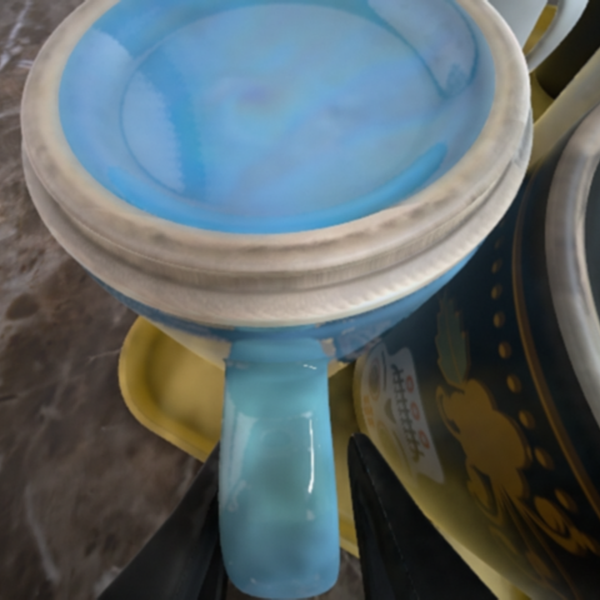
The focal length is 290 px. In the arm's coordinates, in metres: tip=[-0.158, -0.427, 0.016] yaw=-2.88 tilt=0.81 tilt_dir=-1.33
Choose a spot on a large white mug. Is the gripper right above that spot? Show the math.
Large white mug: pixel (559, 24)
Spot straight below the gripper: (292, 444)
Gap right in the picture ≈ 0.123 m
Gap up in the picture ≈ 0.173 m
Picture right, in the arm's axes = (cos(yaw), sin(yaw)) = (cos(-2.88), sin(-2.88)) = (-0.966, -0.259)
Picture up, in the arm's axes = (-sin(yaw), cos(yaw)) = (0.259, -0.966)
Move = gap right × picture right + gap up × picture up = 0.123 × (-0.966, -0.259) + 0.173 × (0.259, -0.966) = (-0.074, -0.199) m
New position = tip + move = (-0.158, -0.427) + (-0.074, -0.199) = (-0.232, -0.626) m
Length of the move = √((-0.074)² + (-0.199)²) = 0.212 m
Lined up (within 0.02 m)? 0.212 ≥ 0.02, so no
